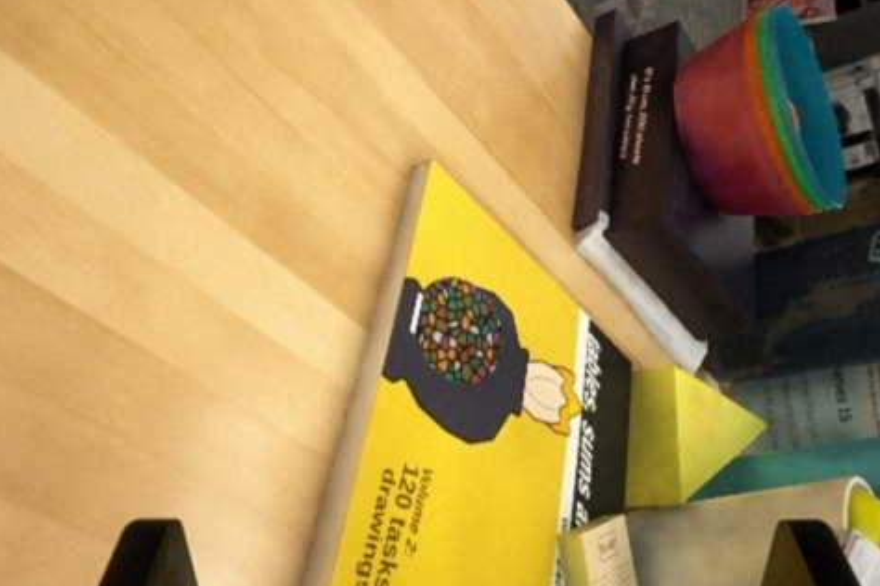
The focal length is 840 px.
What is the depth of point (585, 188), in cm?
49.0
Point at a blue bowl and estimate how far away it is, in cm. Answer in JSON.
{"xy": [806, 80], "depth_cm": 54.3}
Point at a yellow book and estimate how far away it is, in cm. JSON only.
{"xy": [461, 507], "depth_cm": 32.4}
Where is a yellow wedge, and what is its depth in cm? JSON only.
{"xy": [665, 414], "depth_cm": 45.6}
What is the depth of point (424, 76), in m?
0.39
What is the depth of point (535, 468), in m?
0.37
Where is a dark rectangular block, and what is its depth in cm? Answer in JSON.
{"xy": [674, 223], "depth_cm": 45.5}
